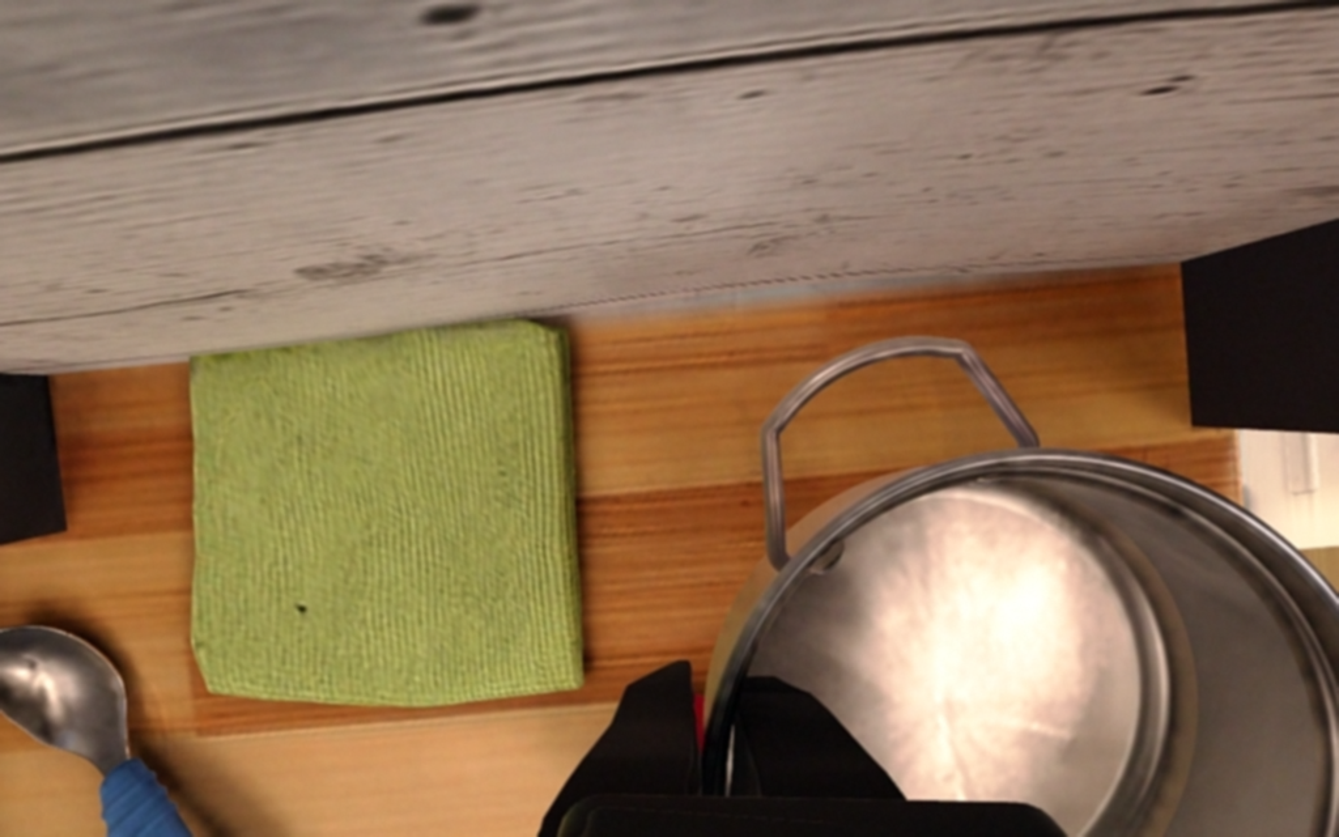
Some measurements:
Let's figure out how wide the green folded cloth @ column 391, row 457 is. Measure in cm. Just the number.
10.6
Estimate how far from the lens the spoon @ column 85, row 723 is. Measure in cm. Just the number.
17.2
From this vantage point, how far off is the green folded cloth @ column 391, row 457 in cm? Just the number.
16.2
